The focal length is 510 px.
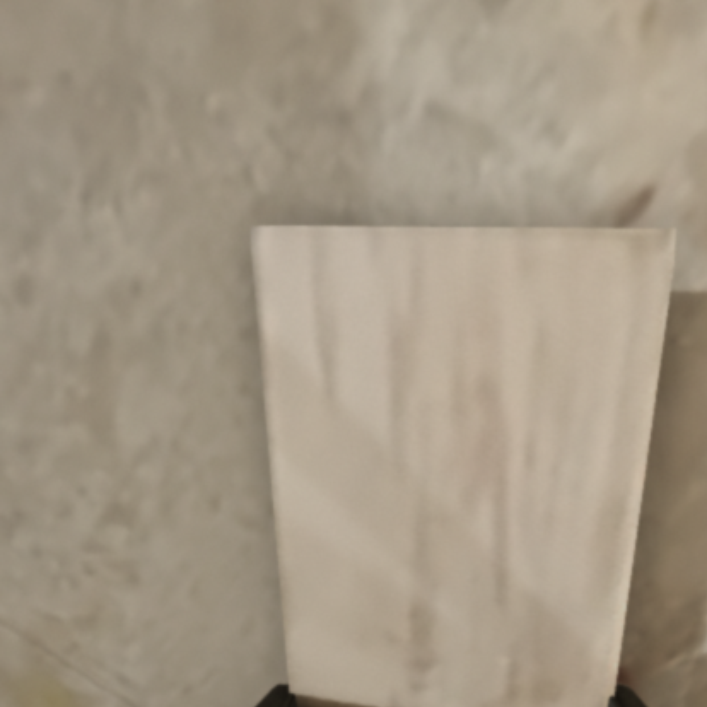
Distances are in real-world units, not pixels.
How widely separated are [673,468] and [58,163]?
0.127m

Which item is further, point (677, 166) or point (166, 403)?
point (166, 403)

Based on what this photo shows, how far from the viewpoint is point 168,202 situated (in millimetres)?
108

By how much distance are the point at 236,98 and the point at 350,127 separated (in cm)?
2.0

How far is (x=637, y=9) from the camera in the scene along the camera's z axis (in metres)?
0.091

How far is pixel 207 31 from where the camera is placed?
0.345 ft

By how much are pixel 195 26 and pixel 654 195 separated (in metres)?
0.082

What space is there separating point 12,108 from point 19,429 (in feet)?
0.187

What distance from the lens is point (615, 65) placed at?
0.301 feet

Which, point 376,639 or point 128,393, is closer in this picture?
point 376,639

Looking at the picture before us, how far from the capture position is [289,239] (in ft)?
0.256

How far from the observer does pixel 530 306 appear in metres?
0.071

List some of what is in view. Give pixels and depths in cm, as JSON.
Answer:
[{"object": "wood block", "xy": [388, 431], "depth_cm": 7.6}]

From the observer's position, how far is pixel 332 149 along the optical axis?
0.102 meters

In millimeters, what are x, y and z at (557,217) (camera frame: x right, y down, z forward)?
(39, -22, 94)

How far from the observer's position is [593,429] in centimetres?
7.0

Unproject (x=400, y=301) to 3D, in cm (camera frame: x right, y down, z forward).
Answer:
(0.9, -0.5, 7.5)
